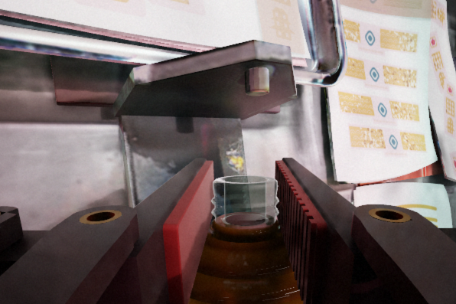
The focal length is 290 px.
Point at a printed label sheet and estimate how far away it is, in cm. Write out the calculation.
Location: (391, 50)
Edges: (377, 13), (386, 177)
Apparent size = √((386 − 377)² + (177 − 13)²) = 164 px
True size ≈ 22.2 cm
Depth = focal length × true size / apparent size = 290 × 22.2 / 164 = 39.3 cm
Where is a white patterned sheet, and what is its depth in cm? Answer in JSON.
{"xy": [405, 1], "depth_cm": 39.7}
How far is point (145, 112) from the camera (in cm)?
21.4
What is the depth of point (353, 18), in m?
0.365
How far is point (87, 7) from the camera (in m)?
0.164
